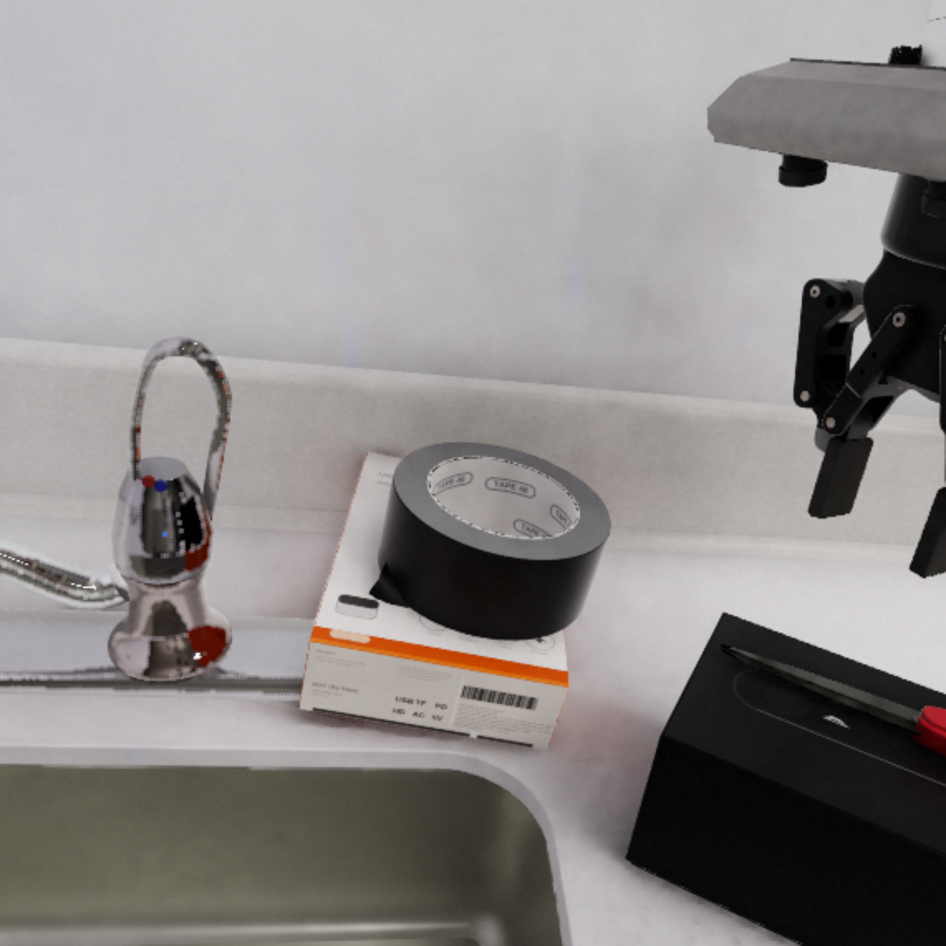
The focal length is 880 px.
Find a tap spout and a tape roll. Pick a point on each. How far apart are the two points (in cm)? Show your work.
Tap spout: at (91, 595), depth ≈ 41.3 cm
Tape roll: at (511, 511), depth ≈ 50.7 cm
Offset in the image plane ≈ 19.8 cm
Depth offset = 50.7 - 41.3 = 9.4 cm
Straight-line distance = √(offset in the image plane² + depth offset²) = √(19.8² + 9.4²) = 21.9 cm
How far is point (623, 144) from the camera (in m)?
0.51
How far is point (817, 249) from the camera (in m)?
0.56
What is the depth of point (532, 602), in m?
0.43
